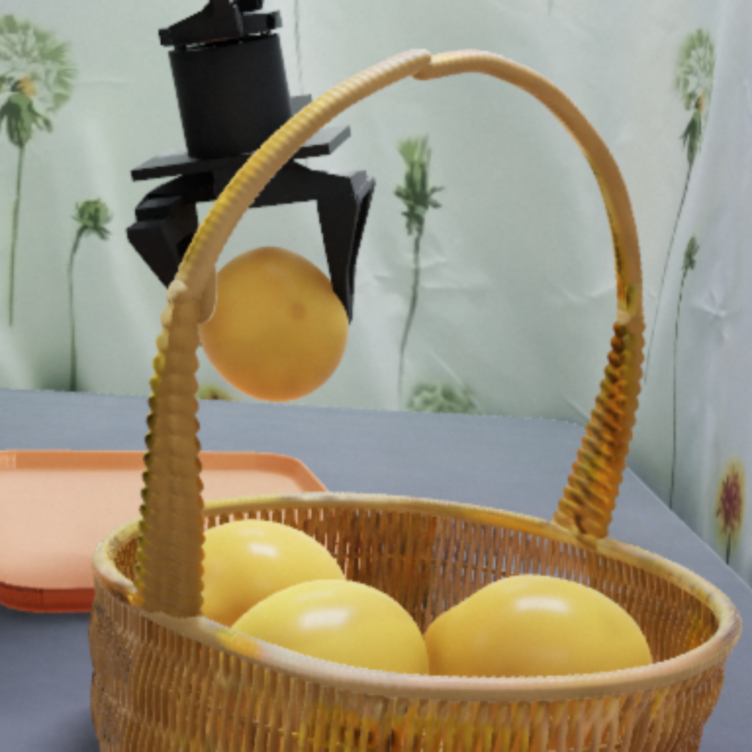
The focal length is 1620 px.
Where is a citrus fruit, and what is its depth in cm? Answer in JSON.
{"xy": [265, 322], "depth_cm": 81.0}
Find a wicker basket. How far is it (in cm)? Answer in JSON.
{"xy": [145, 578], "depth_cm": 55.4}
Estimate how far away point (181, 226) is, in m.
0.848
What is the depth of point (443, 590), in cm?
74.9
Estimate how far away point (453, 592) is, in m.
0.747
